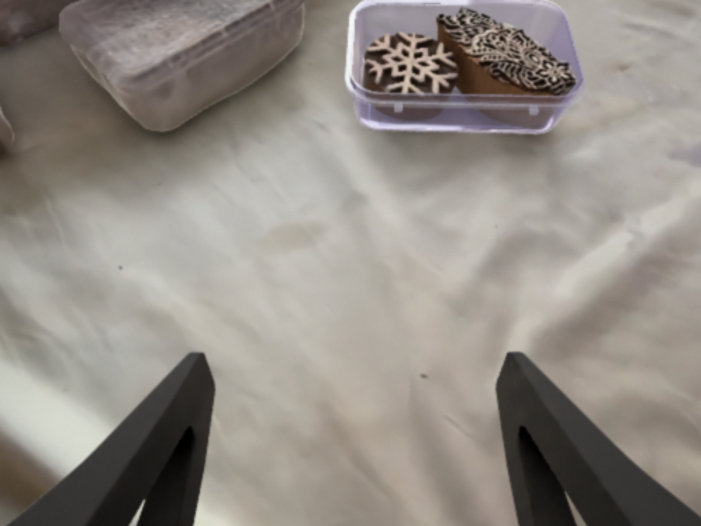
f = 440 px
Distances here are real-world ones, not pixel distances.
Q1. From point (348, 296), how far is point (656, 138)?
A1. 21.9 centimeters

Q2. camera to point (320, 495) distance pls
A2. 18.8 centimeters

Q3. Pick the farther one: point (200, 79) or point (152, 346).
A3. point (200, 79)

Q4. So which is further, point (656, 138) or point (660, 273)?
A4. point (656, 138)

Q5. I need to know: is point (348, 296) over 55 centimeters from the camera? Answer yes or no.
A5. no

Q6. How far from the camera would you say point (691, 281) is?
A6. 23.1 centimeters

